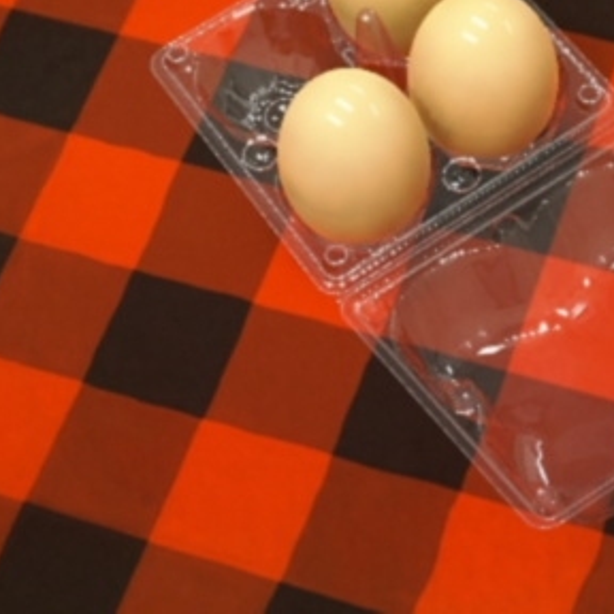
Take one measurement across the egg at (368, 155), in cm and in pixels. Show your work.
Actual size ~ 4.4 cm
Edges: (277, 155), (430, 155)
Apparent size = 430 - 277 = 153 px
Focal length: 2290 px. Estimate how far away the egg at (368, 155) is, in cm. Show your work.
Distance = focal length * actual size / apparent size = 2290 * 4.4 / 153 = 65.9 cm
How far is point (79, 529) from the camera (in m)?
0.657
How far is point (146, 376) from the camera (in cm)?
68.1
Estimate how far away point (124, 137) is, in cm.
73.0
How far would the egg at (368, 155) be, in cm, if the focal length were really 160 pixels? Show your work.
Distance = focal length * actual size / apparent size = 160 * 4.4 / 153 = 4.6 cm
